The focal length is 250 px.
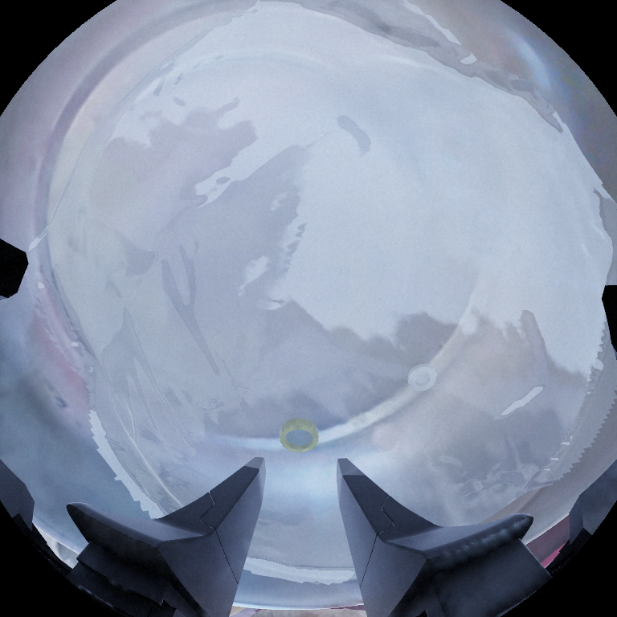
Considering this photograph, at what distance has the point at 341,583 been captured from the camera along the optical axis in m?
0.077

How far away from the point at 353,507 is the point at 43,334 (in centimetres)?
17.2

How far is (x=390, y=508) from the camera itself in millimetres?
53

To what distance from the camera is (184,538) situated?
0.031 m

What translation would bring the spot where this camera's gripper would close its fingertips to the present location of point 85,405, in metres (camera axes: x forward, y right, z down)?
(0.006, -0.130, -0.011)

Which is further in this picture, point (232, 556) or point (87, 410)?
point (87, 410)

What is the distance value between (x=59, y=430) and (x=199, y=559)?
134mm

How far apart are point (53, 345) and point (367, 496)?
6.64 inches

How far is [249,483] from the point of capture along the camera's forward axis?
7.0 centimetres

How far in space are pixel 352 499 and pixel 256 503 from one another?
0.037m

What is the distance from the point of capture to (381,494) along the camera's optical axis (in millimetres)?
61

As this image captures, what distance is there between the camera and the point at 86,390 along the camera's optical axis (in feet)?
0.329

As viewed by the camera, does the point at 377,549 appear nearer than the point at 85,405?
Yes

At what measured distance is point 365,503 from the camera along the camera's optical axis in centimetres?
5.7

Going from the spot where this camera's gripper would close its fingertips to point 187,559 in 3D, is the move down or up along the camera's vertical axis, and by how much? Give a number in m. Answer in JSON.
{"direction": "up", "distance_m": 0.016}

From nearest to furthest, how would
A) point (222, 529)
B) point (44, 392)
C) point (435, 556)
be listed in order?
1. point (435, 556)
2. point (222, 529)
3. point (44, 392)

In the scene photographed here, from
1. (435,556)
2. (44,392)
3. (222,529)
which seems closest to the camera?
(435,556)

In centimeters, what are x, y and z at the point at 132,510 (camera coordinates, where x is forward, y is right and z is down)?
(8.8, -10.6, 12.2)

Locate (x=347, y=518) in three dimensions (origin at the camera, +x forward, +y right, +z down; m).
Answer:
(0.066, 0.014, 0.075)

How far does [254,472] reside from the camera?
77 mm

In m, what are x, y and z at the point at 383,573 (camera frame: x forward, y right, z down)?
(0.034, 0.018, 0.064)

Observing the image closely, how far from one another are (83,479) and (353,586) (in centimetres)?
16.6

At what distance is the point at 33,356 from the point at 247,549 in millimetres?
150

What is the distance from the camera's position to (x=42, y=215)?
6.6 cm

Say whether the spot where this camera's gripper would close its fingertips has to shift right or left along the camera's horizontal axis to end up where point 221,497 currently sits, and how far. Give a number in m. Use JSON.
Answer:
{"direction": "left", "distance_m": 0.023}

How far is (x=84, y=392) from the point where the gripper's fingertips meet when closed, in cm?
13.0
